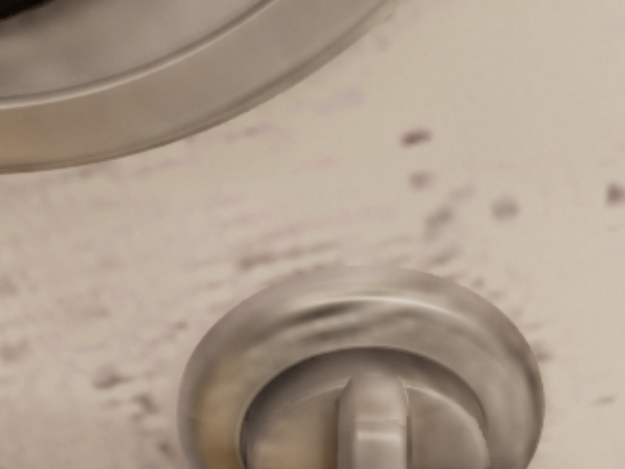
Depth reading at the surface at 574,405?
Answer: About 13.0 centimeters.
Estimate how far from the lens the surface at 135,411 is.
Answer: About 12.8 centimeters.
depth from camera for the surface at 601,223
Answer: About 11.4 centimeters.
